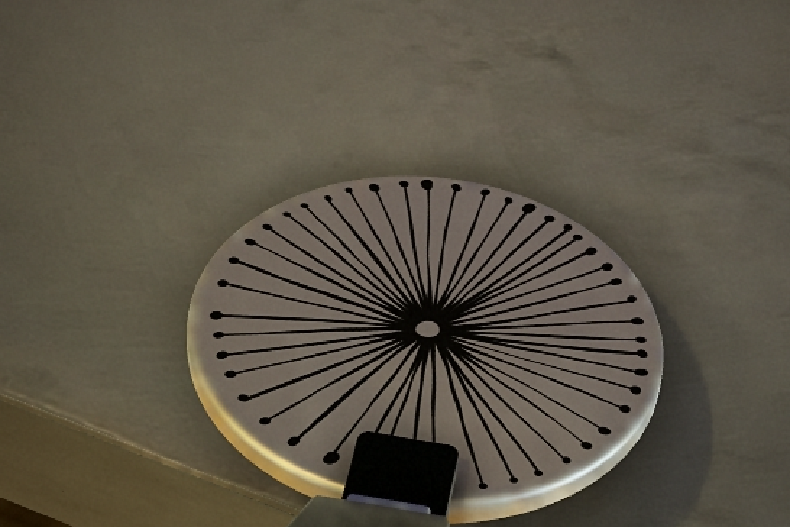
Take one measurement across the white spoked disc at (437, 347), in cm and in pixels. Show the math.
Actual size ≈ 10.4 cm
Edges: (191, 301), (659, 390)
Size in pixels = sqrt((659 - 191)^2 + (390 - 301)^2) = 476 px
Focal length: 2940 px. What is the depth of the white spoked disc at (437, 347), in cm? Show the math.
Depth = focal length * actual size / size in pixels = 2940 * 10.4 / 476 = 64.2 cm
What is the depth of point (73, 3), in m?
0.72
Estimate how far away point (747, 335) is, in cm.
68.3
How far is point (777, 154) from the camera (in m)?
0.70
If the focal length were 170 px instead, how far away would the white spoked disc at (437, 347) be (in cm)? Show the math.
Depth = focal length * actual size / size in pixels = 170 * 10.4 / 476 = 3.7 cm
